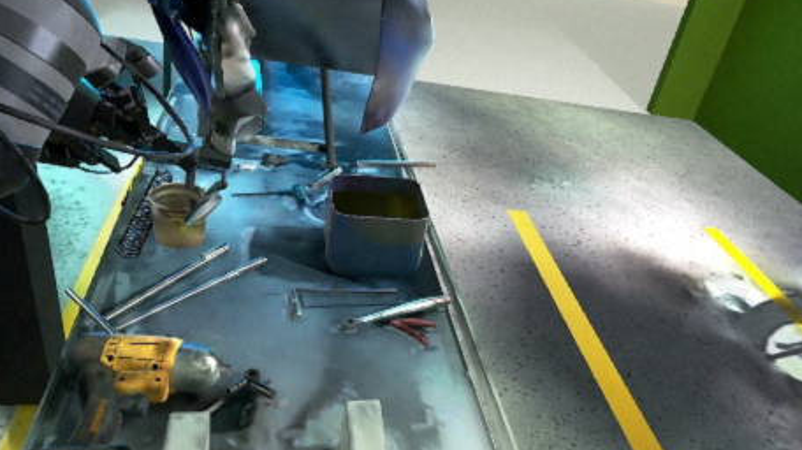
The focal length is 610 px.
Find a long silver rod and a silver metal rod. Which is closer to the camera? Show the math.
Long silver rod: at (162, 285), depth ≈ 92.8 cm
Silver metal rod: at (118, 329), depth ≈ 84.1 cm
Depths: 84.1 < 92.8
Closer to the camera: silver metal rod
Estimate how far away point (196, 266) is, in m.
0.982
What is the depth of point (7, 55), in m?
0.415
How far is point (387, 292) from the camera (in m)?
1.047
